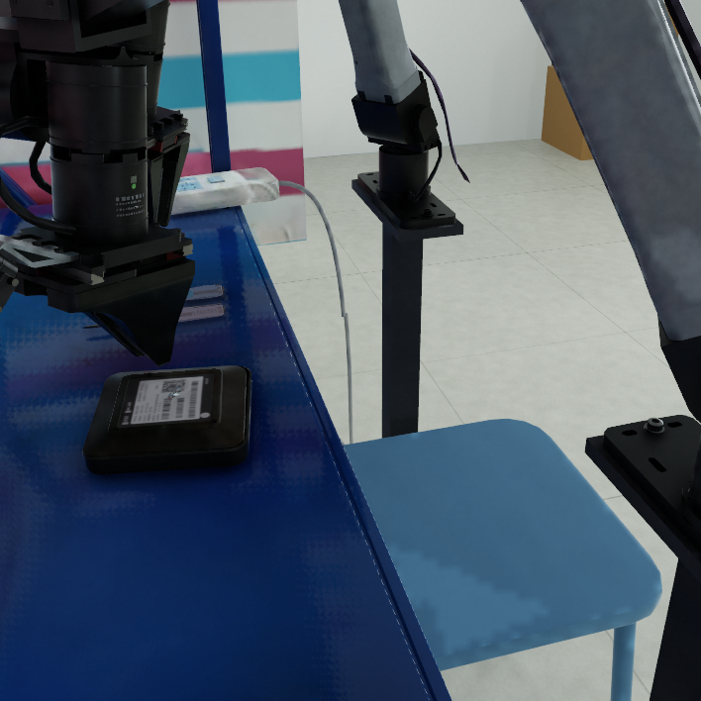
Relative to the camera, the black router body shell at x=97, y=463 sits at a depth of 54.2 cm.
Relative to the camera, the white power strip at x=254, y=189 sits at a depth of 102.6 cm.
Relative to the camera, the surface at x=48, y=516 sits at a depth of 51.5 cm.
